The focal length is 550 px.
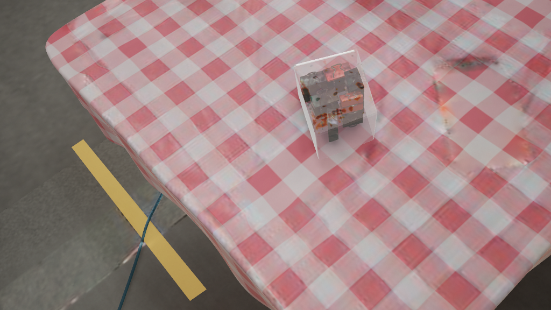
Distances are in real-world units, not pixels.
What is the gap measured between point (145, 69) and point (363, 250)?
16.36 inches

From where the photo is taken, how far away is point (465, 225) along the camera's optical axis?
59.5 centimetres

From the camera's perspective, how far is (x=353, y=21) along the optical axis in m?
0.795

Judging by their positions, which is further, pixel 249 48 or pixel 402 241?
pixel 249 48

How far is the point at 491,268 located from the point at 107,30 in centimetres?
64.3

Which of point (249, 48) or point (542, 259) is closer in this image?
point (542, 259)

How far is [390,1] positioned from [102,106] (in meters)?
0.444

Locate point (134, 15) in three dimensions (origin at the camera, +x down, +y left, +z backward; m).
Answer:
(-0.220, 0.222, -0.864)

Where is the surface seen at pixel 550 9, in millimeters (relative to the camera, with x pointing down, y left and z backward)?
(-202, -382, -761)

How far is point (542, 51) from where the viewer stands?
72.0cm

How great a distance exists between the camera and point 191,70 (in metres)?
0.780

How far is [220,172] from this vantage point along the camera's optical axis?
26.54 inches

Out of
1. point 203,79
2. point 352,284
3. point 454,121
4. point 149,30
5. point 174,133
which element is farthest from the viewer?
point 149,30

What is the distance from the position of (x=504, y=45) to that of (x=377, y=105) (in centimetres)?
19.7

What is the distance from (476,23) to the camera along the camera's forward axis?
763 millimetres

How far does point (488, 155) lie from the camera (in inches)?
25.22

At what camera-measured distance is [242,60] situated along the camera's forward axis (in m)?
0.778
